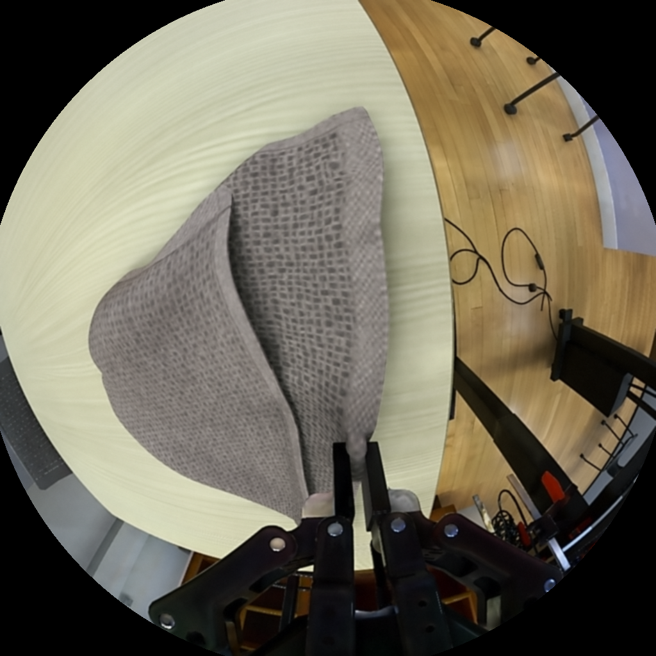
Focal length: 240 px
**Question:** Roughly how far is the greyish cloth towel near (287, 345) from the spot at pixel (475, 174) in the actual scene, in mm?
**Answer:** I get 1006 millimeters.

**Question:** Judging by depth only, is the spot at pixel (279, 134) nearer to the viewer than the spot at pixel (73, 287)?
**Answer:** yes

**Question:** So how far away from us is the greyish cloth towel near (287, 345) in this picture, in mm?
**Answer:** Approximately 123 millimeters.

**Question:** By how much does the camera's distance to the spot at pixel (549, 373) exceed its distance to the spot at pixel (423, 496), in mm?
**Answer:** Close to 734 millimeters.

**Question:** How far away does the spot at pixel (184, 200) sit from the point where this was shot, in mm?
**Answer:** About 108 millimeters from the camera.

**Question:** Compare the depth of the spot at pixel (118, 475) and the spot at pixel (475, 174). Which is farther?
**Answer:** The spot at pixel (475, 174) is deeper.

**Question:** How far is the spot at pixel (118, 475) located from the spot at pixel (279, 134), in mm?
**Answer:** About 488 millimeters.

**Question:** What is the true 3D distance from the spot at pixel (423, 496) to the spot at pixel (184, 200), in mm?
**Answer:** My estimate is 315 millimeters.

